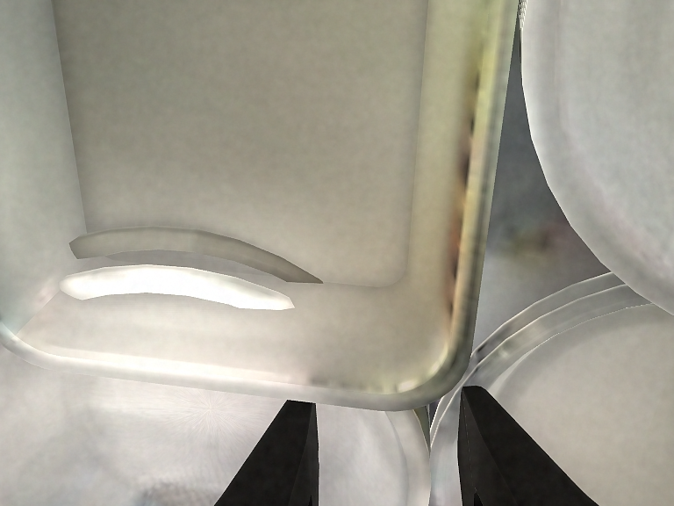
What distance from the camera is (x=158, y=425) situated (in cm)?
12.9

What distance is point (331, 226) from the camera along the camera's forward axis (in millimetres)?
93

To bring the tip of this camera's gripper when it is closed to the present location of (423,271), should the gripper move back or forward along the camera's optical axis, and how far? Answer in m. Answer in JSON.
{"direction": "back", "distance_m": 0.021}

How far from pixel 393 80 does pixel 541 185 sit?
0.143ft

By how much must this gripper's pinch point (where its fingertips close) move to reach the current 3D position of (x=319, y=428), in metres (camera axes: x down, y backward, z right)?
(0.005, -0.016, -0.011)

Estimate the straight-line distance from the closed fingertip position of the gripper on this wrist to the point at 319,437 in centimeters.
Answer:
2.2

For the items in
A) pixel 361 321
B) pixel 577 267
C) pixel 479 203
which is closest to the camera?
pixel 479 203

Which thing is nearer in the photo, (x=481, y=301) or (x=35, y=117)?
(x=35, y=117)

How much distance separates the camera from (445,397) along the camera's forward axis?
0.115 meters

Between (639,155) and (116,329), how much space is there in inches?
2.72

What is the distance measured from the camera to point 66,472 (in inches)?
5.06

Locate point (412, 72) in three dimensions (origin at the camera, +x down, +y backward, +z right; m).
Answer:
(-0.020, -0.083, 0.009)

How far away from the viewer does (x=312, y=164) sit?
9.0cm

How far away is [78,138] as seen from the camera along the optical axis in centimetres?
9.3

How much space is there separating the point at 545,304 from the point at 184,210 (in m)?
0.053

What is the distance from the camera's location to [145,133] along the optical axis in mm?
91

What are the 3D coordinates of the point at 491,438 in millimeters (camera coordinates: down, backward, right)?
(22, -87, 18)

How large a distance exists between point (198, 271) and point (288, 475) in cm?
2.9

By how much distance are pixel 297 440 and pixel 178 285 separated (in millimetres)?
25

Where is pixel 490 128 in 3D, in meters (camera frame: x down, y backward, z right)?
(-0.012, -0.069, 0.014)

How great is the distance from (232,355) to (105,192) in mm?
28

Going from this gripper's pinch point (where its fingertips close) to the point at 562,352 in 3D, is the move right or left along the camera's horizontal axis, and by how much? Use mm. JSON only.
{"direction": "right", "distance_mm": 30}

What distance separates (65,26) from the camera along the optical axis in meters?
0.087

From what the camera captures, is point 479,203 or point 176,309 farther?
point 176,309

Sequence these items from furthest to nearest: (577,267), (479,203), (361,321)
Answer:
(577,267) > (361,321) > (479,203)

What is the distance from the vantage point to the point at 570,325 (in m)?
0.103
